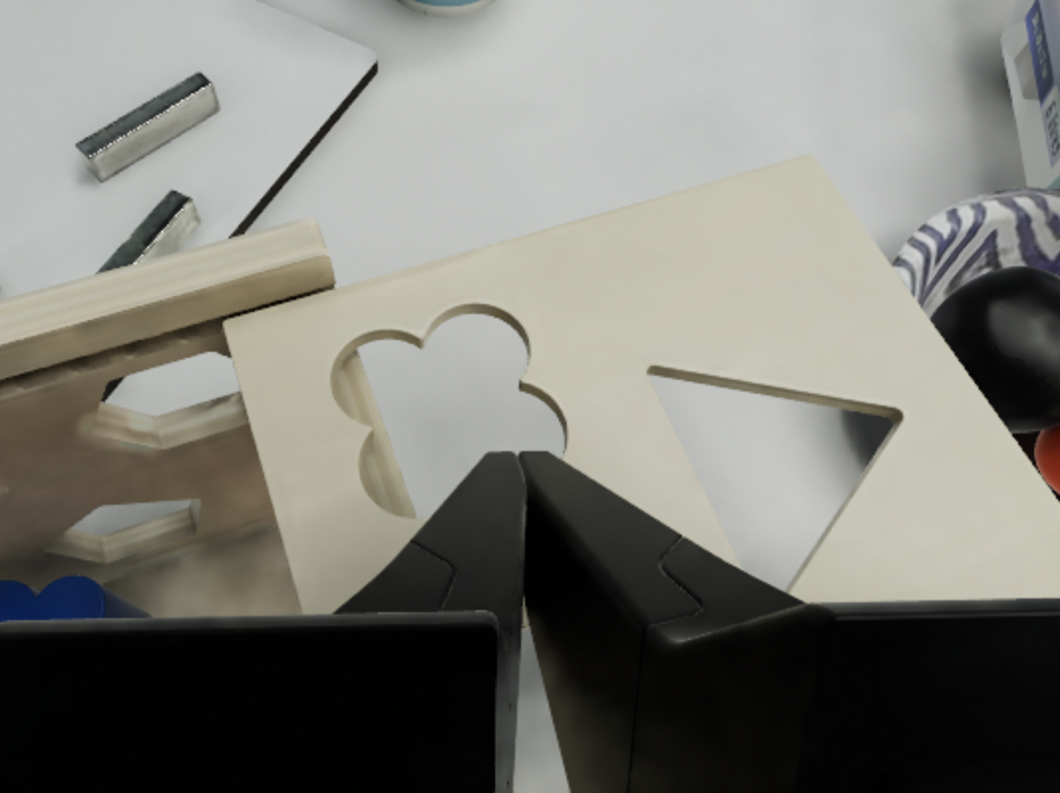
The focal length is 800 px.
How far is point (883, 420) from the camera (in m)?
0.298
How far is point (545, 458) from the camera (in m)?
0.104
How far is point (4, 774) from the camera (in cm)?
3.8
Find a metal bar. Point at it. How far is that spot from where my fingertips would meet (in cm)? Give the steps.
Where the fingertips would meet: at (512, 488), depth: about 11.2 cm
Metal bar: at (138, 124), depth: about 32.1 cm
Forward = object depth - fingertip depth = 32.1 - 11.2 = 20.9 cm
Right of the fingertips: about -13.9 cm
Down from the fingertips: about -12.2 cm
Straight-line distance = sqrt(forward^2 + right^2 + down^2) = sqrt(20.9^2 + (-13.9)^2 + (-12.2)^2) = 27.9 cm
